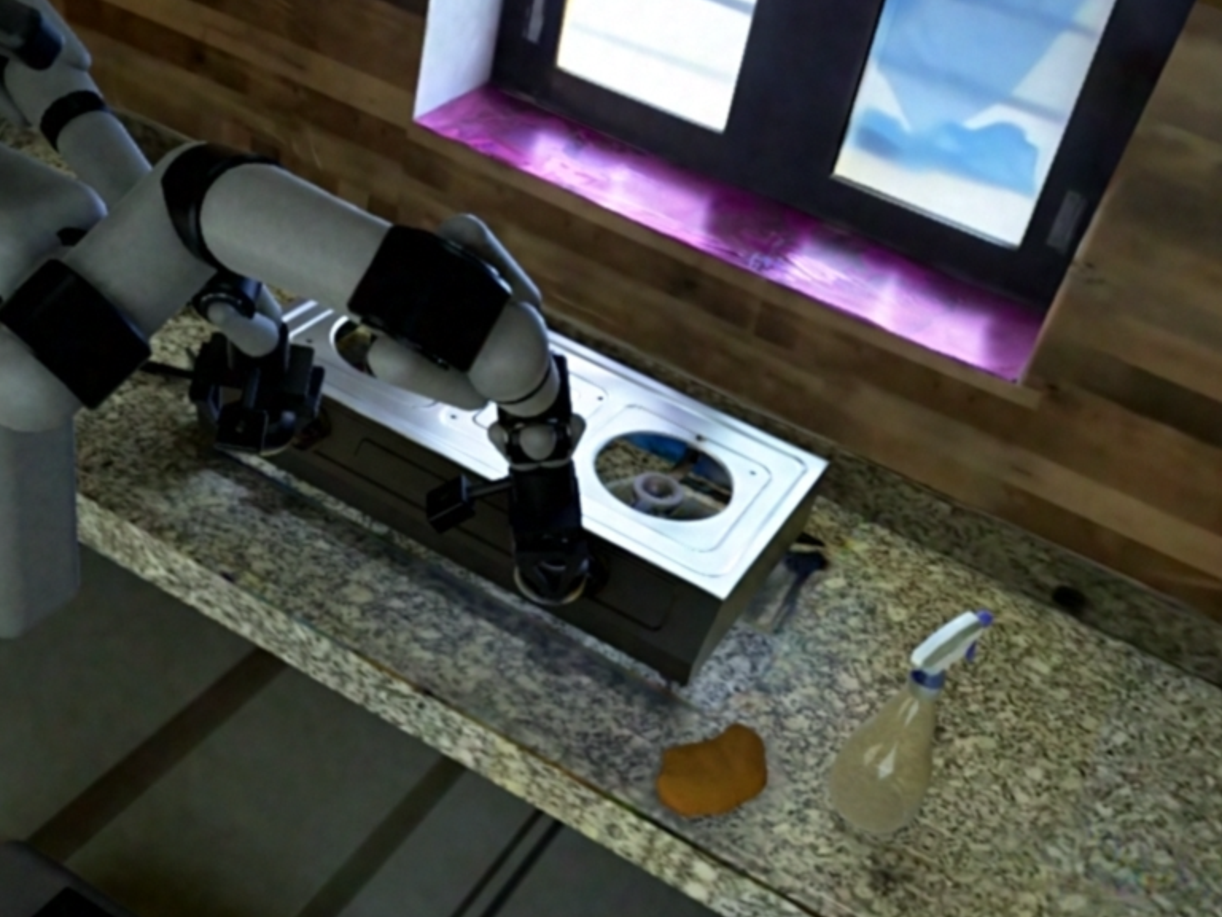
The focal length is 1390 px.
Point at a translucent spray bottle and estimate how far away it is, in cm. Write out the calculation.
Pixel: (901, 753)
Opposite edges: (845, 741), (930, 779)
Span in the image = √((930 − 845)² + (779 − 741)²) = 93 px
Actual span ≈ 8.9 cm
Depth = focal length × actual span / span in the image = 1390 × 8.9 / 93 = 133.0 cm
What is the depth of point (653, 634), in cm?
143.0
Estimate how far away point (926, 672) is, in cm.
129.3
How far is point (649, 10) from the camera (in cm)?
184.5
